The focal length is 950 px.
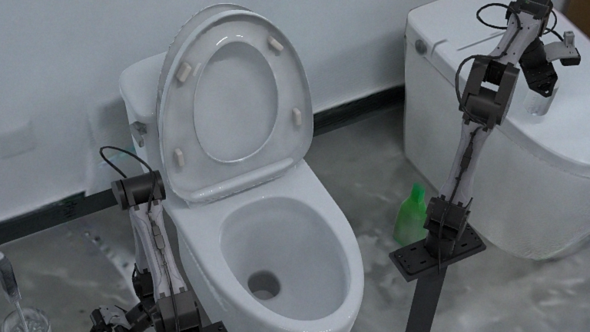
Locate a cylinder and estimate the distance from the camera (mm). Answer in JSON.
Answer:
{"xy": [541, 103], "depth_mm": 2231}

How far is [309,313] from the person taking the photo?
2.248 metres

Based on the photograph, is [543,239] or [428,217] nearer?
[428,217]

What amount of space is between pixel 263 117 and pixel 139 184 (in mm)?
429

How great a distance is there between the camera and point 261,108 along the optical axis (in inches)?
86.98

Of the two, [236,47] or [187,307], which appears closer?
[187,307]

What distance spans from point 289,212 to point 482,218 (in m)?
0.632

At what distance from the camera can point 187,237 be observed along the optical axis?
2.159 meters

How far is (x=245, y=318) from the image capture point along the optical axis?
2.060 meters

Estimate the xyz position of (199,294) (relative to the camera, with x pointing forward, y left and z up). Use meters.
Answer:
(2.489, 0.250, -0.336)

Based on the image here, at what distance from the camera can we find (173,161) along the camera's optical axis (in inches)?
83.58

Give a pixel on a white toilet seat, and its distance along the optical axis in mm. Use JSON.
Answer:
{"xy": [296, 105], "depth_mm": 2211}

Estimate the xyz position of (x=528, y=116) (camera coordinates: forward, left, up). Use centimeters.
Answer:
(232.9, -57.1, 12.1)

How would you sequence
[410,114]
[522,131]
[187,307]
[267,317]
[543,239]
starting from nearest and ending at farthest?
[187,307] → [267,317] → [522,131] → [543,239] → [410,114]

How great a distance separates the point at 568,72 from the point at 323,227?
77.2 cm

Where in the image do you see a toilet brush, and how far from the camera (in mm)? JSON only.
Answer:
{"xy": [10, 286], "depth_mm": 2162}

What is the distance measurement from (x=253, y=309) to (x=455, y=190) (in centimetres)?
49.7

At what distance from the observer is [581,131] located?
2311 mm

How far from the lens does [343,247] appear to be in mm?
2159

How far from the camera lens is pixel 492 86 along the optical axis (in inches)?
93.87
